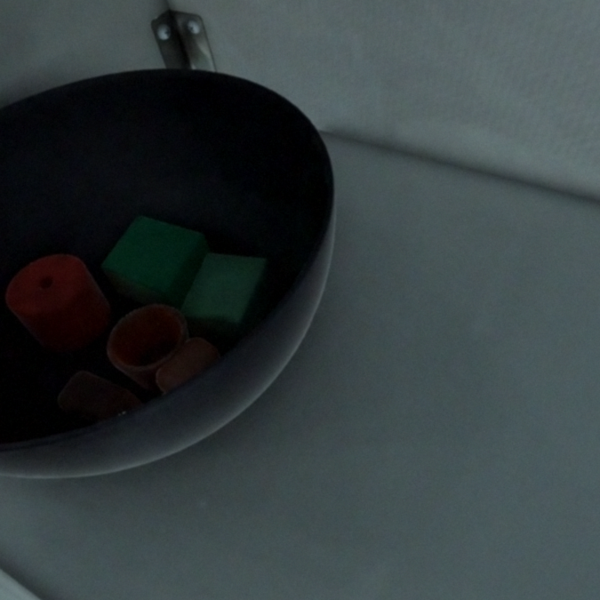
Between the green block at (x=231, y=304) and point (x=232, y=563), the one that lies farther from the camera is the green block at (x=231, y=304).
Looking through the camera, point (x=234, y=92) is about two hundred twenty-four millimetres away.
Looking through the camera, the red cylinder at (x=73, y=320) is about two hundred twenty-one millimetres away.
